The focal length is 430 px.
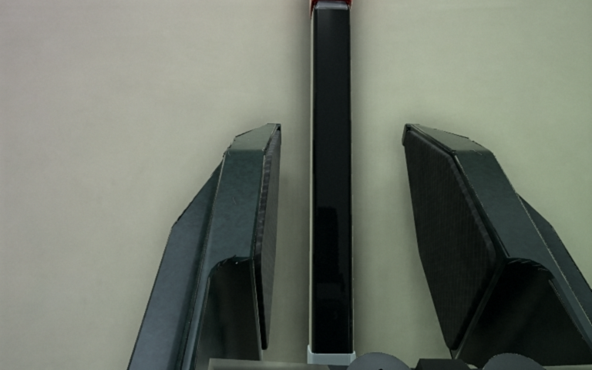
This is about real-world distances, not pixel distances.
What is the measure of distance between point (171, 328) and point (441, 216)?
0.051 m

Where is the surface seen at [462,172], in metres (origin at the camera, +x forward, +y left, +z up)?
(0.073, -0.028, 0.002)

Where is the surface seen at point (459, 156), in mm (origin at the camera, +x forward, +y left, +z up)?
(76, -29, 5)

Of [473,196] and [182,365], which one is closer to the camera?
[182,365]

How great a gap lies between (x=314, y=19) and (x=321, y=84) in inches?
0.70

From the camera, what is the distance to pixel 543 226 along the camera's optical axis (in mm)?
72

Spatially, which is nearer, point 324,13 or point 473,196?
point 473,196

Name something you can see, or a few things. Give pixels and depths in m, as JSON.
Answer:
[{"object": "black marker", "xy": [334, 301], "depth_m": 0.099}]

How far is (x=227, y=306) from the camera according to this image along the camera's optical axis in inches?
2.52

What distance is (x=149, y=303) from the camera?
6.1cm

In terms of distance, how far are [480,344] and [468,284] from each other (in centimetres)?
1.2

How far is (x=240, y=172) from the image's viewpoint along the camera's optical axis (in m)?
0.073

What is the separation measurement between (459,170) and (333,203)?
0.035 metres

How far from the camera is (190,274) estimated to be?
0.211 feet

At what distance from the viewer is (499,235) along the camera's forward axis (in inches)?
2.43

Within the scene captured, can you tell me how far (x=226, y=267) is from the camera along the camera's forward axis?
5.9cm

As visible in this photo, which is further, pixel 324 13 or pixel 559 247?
pixel 324 13

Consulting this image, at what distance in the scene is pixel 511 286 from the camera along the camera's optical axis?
62 mm
